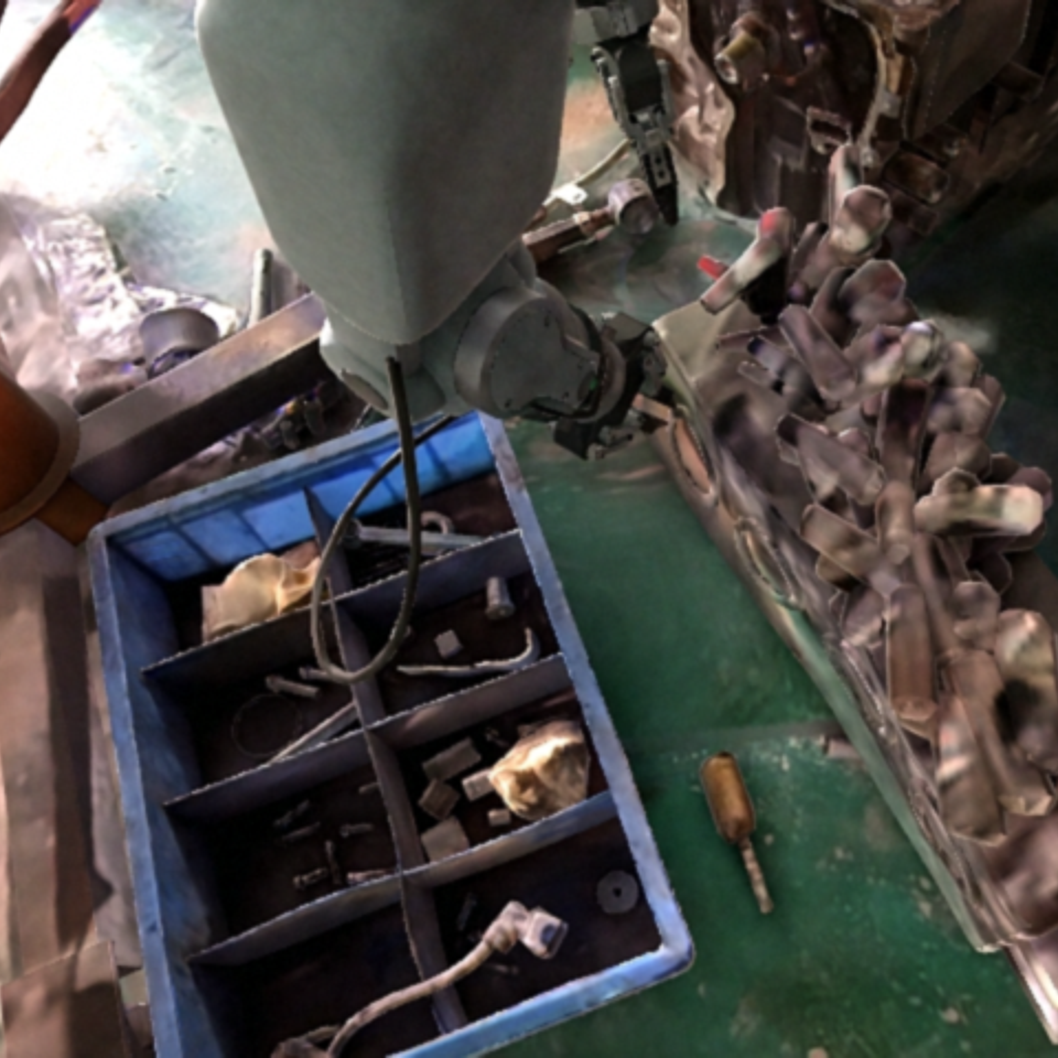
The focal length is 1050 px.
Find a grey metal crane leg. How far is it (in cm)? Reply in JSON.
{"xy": [186, 426], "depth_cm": 85.0}
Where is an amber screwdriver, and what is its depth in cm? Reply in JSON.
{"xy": [735, 812], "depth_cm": 71.5}
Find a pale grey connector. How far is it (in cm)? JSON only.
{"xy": [541, 933], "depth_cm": 62.2}
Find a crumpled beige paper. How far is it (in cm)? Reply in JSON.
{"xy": [547, 774], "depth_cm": 70.3}
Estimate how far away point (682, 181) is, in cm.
100.6
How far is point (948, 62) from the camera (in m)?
0.731
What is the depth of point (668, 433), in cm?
81.7
